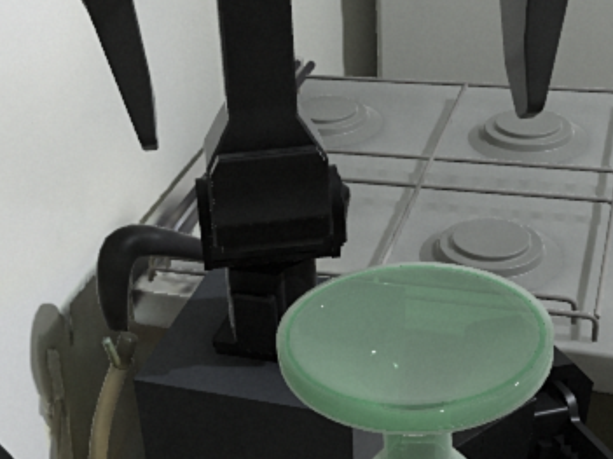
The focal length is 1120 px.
Operator: How much distance separates the camera from the light green goblet at column 379, row 325? Reply in plain English.
Robot: The camera sees the light green goblet at column 379, row 325 at a depth of 0.279 meters.
Operator: Which one is more in the foreground, the spot at pixel column 388, row 95 or the spot at pixel column 67, row 424? Reply in plain English.
Robot: Of the spot at pixel column 388, row 95 and the spot at pixel column 67, row 424, the camera is closer to the spot at pixel column 67, row 424.
Operator: Guess how far the spot at pixel column 254, row 86 is from the lens. Reply in plain English.
Robot: From where the picture was taken, the spot at pixel column 254, row 86 is about 0.608 meters away.
Operator: Which of these is closer to the viewer: the spot at pixel column 35, row 159 or the spot at pixel column 491, row 137? Reply in plain English.
Robot: Of the two, the spot at pixel column 35, row 159 and the spot at pixel column 491, row 137, the one nearest the camera is the spot at pixel column 35, row 159.
Operator: What depth does the camera see the spot at pixel column 591, row 109 at? Reply in plain English.
Robot: The distance from the camera to the spot at pixel column 591, row 109 comes out to 1.266 meters.
Operator: In this picture, how far from the camera is the spot at pixel column 521, row 224? Reply in plain English.
Robot: The camera sees the spot at pixel column 521, row 224 at a depth of 1.029 meters.
Operator: Based on this photo, what's the distance between the spot at pixel column 67, row 424 and the light green goblet at column 379, row 325? Reply in plain English.
Robot: Between the spot at pixel column 67, row 424 and the light green goblet at column 379, row 325, the distance is 0.866 meters.
